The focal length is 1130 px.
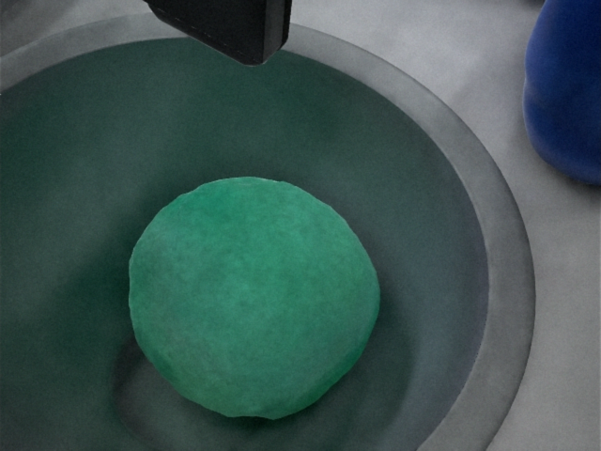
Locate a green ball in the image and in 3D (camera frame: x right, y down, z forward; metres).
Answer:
(268, 278), at (-0.008, 0.013, 0.276)

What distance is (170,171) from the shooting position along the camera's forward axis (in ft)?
1.108

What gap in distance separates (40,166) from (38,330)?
0.046 metres

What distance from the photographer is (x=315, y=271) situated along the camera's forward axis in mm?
280

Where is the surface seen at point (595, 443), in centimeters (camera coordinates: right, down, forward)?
(6.5, 4.8, 24.9)

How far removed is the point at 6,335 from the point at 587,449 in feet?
0.516

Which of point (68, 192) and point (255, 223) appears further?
point (68, 192)

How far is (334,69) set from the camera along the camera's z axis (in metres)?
0.311

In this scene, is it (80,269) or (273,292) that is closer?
(273,292)

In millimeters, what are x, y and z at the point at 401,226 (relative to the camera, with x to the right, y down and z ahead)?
(28, 0, 317)

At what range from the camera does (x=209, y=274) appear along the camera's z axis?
0.913 ft

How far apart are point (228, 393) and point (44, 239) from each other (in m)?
0.080

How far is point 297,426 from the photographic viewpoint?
1.024 ft

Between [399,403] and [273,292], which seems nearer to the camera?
[273,292]

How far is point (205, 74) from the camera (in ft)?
1.065

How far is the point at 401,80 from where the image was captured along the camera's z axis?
0.308m

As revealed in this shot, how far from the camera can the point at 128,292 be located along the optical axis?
33.5 cm

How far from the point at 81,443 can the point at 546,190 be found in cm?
14.0
